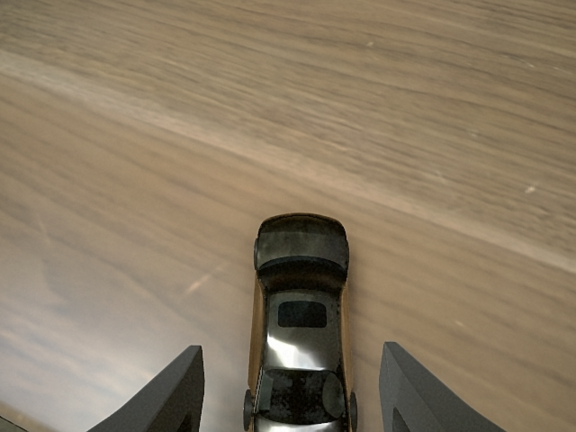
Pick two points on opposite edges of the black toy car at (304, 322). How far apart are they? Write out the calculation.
True span ≈ 2.7 cm
Edge pixels: (252, 322), (348, 322)
Span in pixels = 348 - 252 = 96 px
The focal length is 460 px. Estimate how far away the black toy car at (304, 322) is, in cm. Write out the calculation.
Distance = focal length · true span / span in pixels = 460 · 2.7 / 96 = 12.9 cm
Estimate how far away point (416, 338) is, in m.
0.14
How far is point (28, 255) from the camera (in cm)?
15.2
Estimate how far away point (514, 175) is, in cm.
16.9
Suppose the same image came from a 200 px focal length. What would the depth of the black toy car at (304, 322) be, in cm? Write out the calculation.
Distance = focal length · true span / span in pixels = 200 · 2.7 / 96 = 5.6 cm
